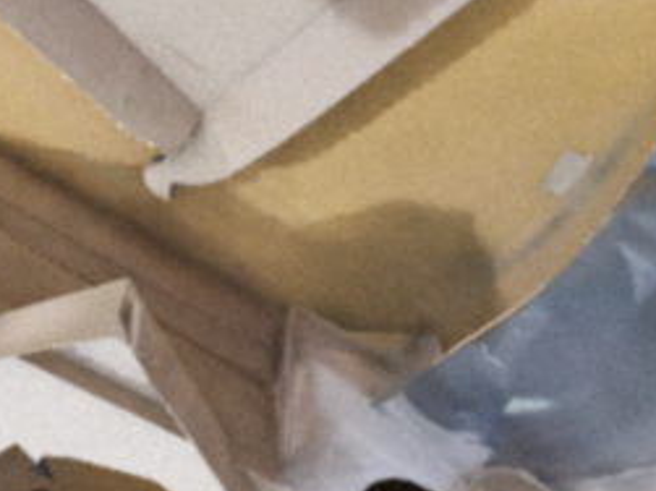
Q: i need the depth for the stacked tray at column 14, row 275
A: approx. 35.5 cm
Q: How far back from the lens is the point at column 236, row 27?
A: approx. 36.2 cm
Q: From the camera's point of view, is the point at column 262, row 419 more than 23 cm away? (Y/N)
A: Y
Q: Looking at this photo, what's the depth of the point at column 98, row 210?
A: approx. 44.0 cm
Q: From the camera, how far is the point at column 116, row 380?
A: approx. 35.6 cm
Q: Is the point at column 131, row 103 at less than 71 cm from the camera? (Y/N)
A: Y
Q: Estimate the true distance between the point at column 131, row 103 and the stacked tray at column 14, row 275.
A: approx. 10.9 cm
